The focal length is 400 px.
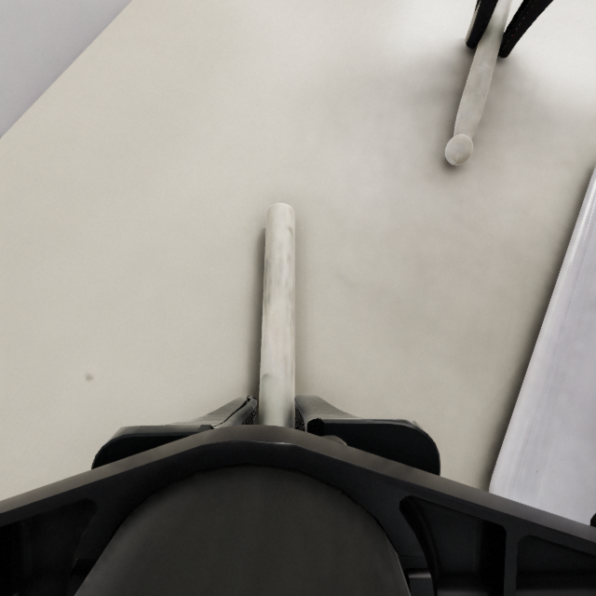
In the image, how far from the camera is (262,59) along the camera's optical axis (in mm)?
269

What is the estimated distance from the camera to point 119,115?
0.243m

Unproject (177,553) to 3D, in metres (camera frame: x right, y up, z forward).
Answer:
(-0.015, -0.032, 0.049)

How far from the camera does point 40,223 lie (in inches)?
8.13

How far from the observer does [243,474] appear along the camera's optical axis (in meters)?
0.066

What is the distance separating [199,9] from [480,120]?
21.6cm

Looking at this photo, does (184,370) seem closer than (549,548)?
No

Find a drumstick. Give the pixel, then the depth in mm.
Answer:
(283,345), 165 mm

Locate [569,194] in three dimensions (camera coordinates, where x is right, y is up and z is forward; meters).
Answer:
(0.154, 0.059, 0.225)

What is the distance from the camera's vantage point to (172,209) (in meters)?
0.213

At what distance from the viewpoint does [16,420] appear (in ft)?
0.539

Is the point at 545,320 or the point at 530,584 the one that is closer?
the point at 530,584

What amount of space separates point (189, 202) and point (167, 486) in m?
0.172

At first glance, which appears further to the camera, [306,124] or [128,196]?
[306,124]

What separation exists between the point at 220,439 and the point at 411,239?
6.53 inches

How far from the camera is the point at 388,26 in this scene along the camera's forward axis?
0.289 meters

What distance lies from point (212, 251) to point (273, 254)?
0.036m

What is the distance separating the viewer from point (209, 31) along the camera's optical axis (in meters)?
0.281
